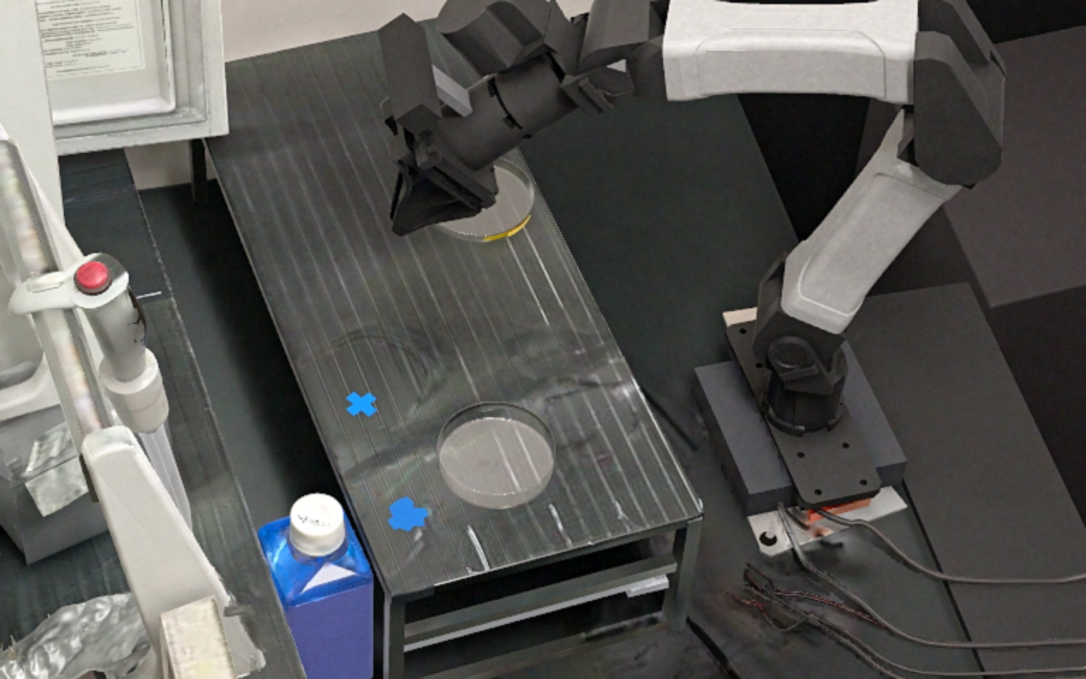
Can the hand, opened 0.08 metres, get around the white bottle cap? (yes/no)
yes
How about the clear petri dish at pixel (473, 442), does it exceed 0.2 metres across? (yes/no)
no
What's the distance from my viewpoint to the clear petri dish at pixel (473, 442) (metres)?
about 1.92 metres
